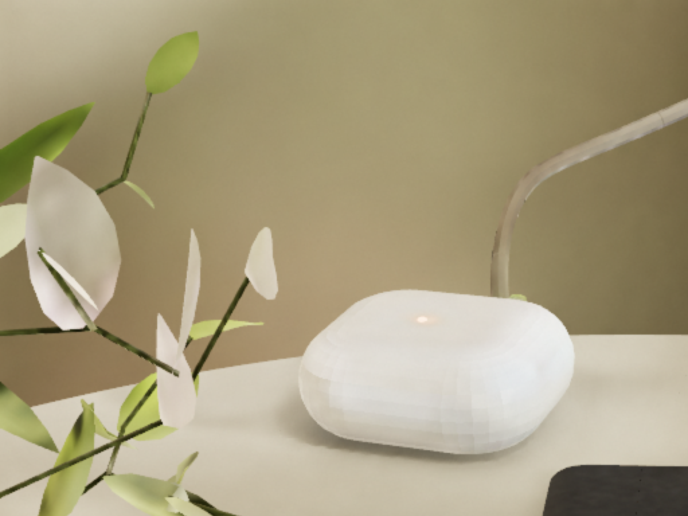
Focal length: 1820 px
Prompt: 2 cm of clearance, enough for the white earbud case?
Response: nope

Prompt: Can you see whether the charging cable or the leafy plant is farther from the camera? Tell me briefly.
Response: The charging cable, I'd say.

